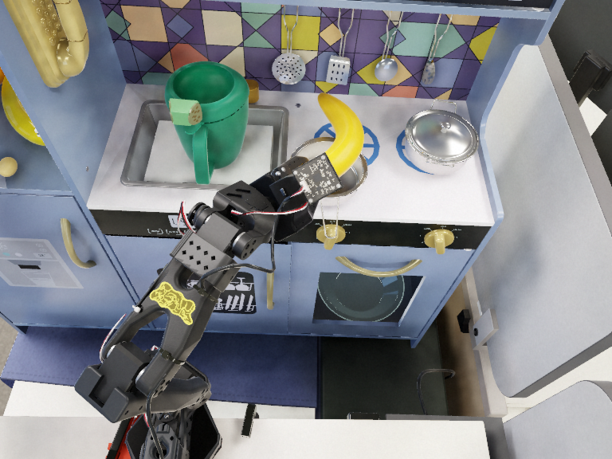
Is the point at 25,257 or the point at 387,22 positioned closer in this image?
the point at 387,22

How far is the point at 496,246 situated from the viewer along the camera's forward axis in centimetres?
86.4

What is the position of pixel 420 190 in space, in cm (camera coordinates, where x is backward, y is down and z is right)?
(-64.5, -5.1, 15.2)

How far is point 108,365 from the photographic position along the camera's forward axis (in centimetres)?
40.0

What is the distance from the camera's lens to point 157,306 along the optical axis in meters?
0.410

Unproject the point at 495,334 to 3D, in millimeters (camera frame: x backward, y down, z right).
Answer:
(-852, 184, 332)

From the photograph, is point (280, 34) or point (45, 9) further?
point (280, 34)

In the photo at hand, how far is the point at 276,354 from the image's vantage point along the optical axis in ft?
3.248

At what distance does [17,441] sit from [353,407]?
0.569m

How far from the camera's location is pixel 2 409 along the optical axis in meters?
1.588

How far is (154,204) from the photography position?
0.611 m

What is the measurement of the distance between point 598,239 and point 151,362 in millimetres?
517

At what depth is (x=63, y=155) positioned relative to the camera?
540 mm

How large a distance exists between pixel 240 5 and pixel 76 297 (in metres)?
0.551

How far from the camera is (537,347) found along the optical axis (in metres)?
0.707

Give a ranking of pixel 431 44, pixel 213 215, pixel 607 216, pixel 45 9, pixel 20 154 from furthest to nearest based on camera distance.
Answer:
pixel 431 44 → pixel 20 154 → pixel 607 216 → pixel 45 9 → pixel 213 215

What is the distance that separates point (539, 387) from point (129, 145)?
0.694 metres

